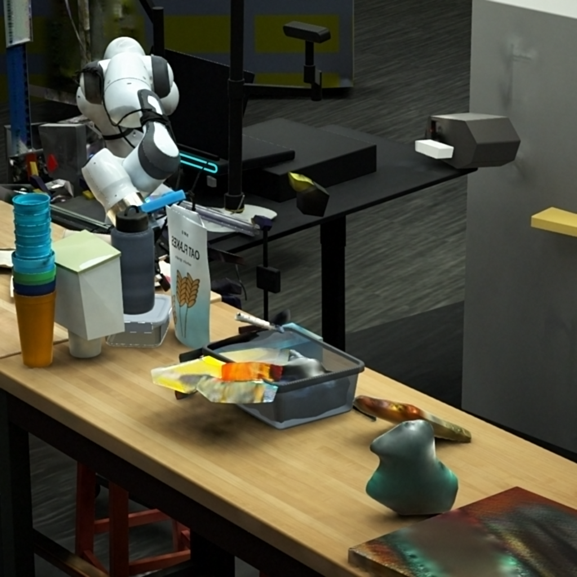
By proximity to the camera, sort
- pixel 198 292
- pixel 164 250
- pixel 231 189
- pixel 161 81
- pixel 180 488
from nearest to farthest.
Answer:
pixel 180 488 → pixel 198 292 → pixel 164 250 → pixel 161 81 → pixel 231 189

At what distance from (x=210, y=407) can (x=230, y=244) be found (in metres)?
1.340

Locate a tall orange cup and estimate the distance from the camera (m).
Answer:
(40, 327), 4.343 m

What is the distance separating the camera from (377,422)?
4.112m

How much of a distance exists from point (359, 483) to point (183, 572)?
1.200 meters

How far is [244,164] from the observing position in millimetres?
5731

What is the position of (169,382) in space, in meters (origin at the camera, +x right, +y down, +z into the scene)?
(-0.224, 0.177, 4.052)

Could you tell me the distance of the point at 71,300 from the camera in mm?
4356

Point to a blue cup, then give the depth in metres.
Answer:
(21,241), 4.290 metres

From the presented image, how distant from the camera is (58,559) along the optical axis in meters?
4.993

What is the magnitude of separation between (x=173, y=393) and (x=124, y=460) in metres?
0.233

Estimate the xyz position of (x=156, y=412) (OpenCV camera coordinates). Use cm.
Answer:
(-25.5, 23.9, 415.9)

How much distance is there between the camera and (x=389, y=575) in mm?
3495

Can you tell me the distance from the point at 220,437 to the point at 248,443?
61 millimetres

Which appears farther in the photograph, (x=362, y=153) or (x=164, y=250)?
(x=362, y=153)

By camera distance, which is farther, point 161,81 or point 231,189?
point 231,189

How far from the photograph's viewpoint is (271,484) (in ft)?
12.624

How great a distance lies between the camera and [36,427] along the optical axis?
431.8 centimetres

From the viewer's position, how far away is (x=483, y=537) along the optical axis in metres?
3.599
